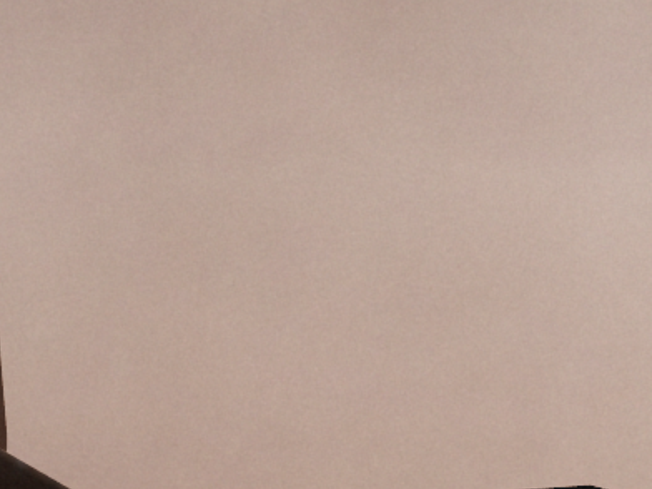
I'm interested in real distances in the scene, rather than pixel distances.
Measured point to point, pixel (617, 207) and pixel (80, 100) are 7.2 in apart.
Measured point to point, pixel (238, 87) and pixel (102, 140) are 2.0 in apart.
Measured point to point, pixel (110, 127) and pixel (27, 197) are 1.5 in apart.
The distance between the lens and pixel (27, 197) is 27.3 in.
